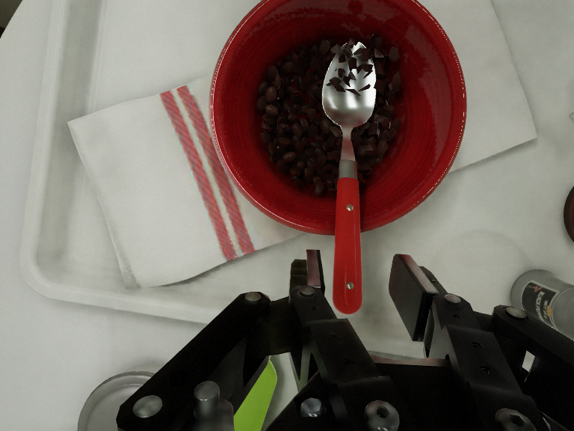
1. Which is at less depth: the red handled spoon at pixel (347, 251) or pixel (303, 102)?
The red handled spoon at pixel (347, 251)
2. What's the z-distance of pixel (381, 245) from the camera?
Roughly 0.287 metres
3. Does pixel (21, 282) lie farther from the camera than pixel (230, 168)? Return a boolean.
True
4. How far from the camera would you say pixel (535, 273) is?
Roughly 0.280 metres
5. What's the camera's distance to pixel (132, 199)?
Roughly 0.268 metres
